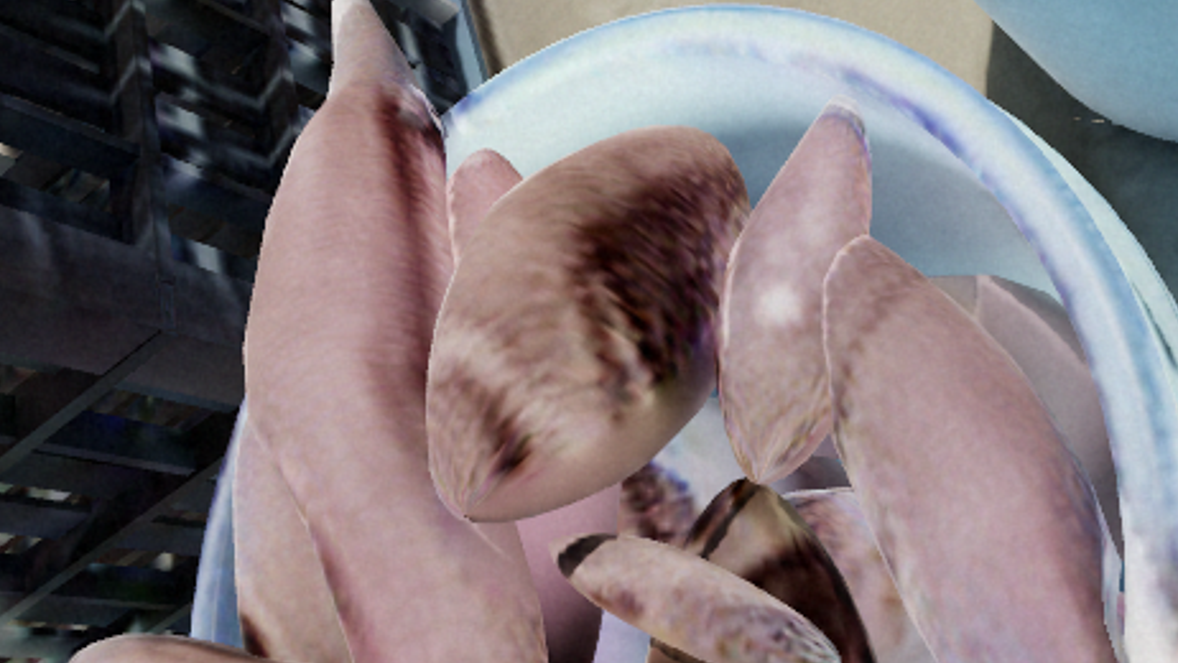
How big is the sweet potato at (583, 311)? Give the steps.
Real span ≈ 6.4 cm
Edge pixels: (542, 514), (621, 132)
Span in the image = sqrt((621 - 542)^2 + (514 - 132)^2) = 390 px
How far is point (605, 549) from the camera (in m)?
0.202
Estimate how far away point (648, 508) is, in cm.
32.0
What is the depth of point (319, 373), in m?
0.210
